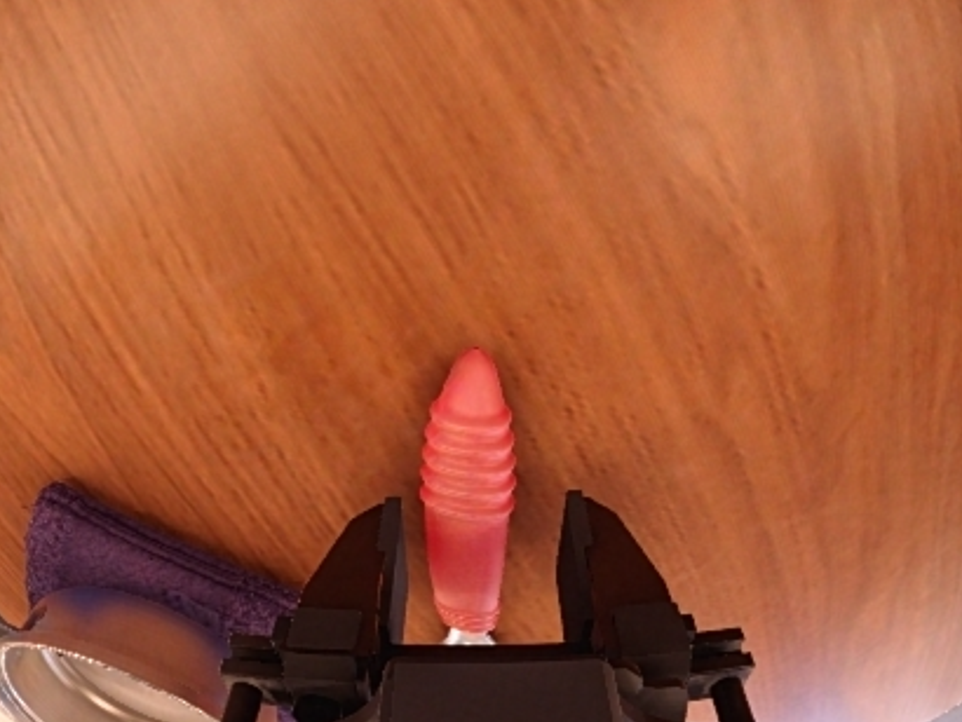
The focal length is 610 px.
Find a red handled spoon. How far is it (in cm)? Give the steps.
Location: (470, 481)
Edges: (420, 495), (513, 495)
Size in pixels = 513 - 420 = 93 px
Actual size ≈ 2.0 cm
Distance from the camera = focal length × actual size / size in pixels = 610 × 2.0 / 93 = 13.1 cm
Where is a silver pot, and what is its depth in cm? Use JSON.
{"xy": [144, 713], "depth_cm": 17.9}
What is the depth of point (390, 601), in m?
0.107
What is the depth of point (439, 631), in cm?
17.4
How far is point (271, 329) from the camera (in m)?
0.128
